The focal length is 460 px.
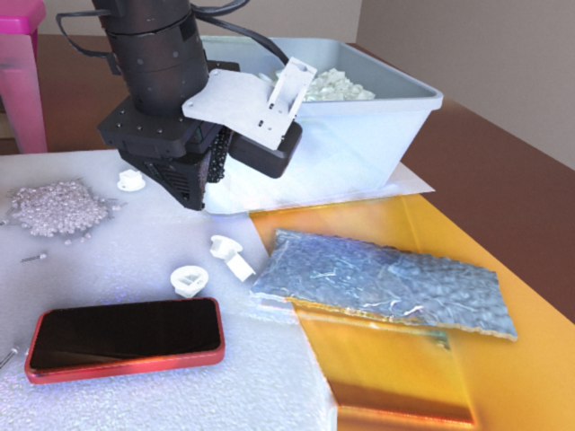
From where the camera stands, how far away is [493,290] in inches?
16.88

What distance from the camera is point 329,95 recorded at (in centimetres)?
63.3

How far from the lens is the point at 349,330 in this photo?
0.390 meters

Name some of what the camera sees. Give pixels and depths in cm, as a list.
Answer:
- black red rounded slab (122, 330): 34.6 cm
- grey plastic bag (341, 272): 41.4 cm
- white plastic holder (224, 246): 44.2 cm
- sheet (405, 184): 62.6 cm

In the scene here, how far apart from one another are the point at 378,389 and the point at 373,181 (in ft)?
0.994

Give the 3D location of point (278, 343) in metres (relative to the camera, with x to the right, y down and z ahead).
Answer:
(-0.007, 0.103, 0.370)

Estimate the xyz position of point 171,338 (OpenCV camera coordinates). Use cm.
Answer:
(-8.8, 9.2, 34.5)

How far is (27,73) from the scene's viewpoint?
3.992 ft

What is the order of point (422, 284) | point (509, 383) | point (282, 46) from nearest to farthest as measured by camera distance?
point (509, 383) → point (422, 284) → point (282, 46)

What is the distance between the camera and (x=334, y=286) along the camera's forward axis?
40.4 centimetres

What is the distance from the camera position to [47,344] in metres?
0.329

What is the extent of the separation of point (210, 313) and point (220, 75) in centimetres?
18.5

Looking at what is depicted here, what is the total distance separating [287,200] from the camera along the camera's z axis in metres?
0.544

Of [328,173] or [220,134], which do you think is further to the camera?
[328,173]

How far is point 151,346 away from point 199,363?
37 mm

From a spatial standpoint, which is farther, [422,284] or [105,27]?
[422,284]

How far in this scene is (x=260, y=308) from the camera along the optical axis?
40.2 cm

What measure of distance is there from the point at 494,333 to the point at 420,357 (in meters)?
0.072
